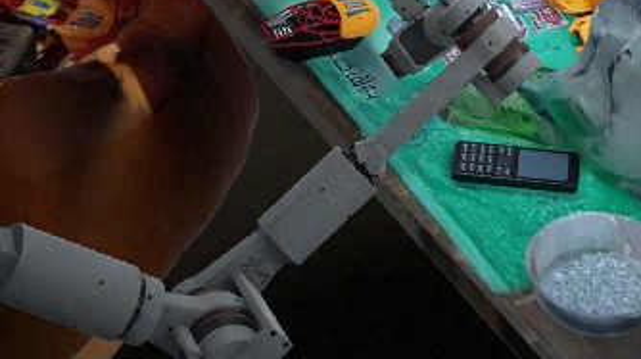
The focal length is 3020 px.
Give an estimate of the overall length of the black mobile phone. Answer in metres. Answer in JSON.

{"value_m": 0.13}

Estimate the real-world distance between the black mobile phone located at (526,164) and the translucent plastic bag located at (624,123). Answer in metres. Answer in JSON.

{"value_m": 0.11}

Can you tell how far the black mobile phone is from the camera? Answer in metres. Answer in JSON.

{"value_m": 2.99}

